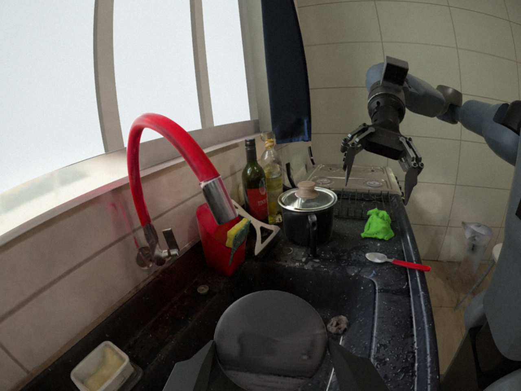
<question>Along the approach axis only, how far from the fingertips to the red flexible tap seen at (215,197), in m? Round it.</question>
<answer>0.10 meters</answer>
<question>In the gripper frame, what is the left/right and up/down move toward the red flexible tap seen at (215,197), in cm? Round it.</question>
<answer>left 5 centimeters, then up 9 centimeters</answer>
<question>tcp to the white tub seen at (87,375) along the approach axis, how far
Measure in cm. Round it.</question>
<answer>11 centimeters</answer>
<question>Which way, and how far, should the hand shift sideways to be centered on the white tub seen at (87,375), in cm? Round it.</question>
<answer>left 31 centimeters</answer>
